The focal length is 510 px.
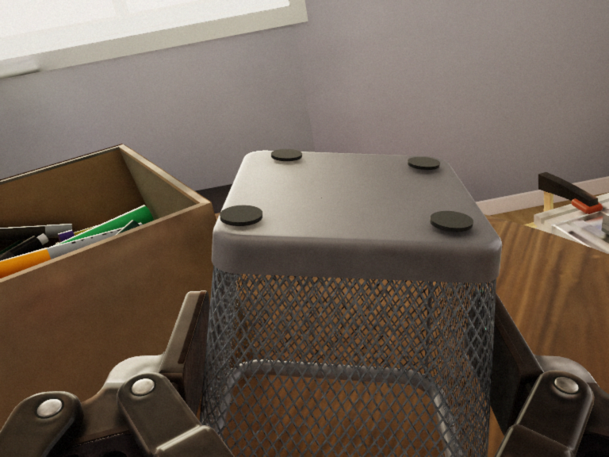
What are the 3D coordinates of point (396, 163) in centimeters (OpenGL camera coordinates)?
(3.0, 2.1, -16.8)

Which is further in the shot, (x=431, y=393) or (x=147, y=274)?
(x=147, y=274)

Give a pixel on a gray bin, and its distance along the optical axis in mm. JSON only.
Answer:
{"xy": [373, 218], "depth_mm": 128}

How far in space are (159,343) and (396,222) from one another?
0.178 meters

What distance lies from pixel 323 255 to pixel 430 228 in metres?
0.027

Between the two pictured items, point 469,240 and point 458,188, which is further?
point 458,188

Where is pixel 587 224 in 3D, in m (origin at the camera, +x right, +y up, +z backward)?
(0.385, 0.006, -0.699)

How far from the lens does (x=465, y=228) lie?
0.391 feet

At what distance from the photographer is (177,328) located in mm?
137

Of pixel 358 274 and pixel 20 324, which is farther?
pixel 20 324

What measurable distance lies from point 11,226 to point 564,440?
0.398 meters

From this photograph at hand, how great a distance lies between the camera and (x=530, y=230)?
0.390 metres

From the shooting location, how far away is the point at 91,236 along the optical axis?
362mm

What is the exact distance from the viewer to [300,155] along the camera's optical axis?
0.166 meters

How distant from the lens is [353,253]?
11.6 centimetres

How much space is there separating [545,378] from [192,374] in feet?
0.281

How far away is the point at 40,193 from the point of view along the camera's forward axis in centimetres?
39.1

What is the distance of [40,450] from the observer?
10.0 centimetres
